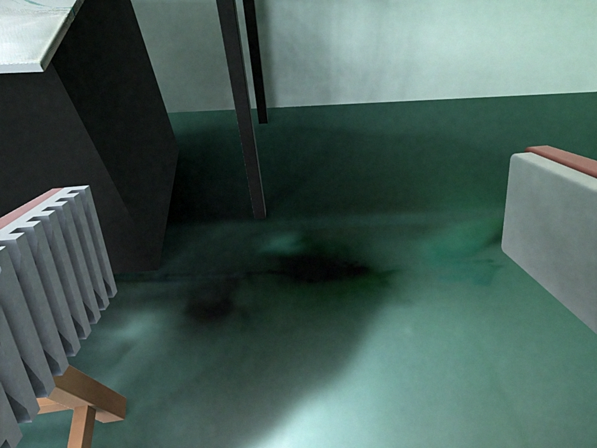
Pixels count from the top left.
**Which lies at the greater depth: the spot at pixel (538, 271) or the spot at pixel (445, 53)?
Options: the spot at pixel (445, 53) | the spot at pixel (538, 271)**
the spot at pixel (445, 53)

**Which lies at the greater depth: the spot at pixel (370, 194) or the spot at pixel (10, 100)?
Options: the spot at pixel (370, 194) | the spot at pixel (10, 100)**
the spot at pixel (370, 194)

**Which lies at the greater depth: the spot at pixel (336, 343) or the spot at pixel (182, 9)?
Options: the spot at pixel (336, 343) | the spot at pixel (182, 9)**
the spot at pixel (182, 9)

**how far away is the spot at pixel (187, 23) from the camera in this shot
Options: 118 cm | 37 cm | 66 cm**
118 cm

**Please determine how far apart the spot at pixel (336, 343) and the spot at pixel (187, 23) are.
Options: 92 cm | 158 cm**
92 cm

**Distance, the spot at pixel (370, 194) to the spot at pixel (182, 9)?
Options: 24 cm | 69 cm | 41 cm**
69 cm

